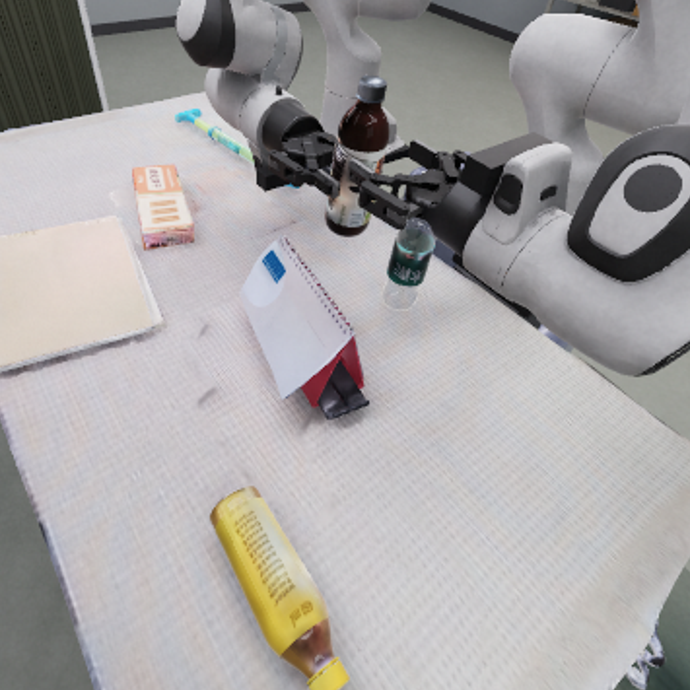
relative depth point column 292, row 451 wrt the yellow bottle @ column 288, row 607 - 16 centimeters.
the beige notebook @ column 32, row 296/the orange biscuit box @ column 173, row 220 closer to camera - The beige notebook.
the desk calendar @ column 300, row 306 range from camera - 61 centimeters.
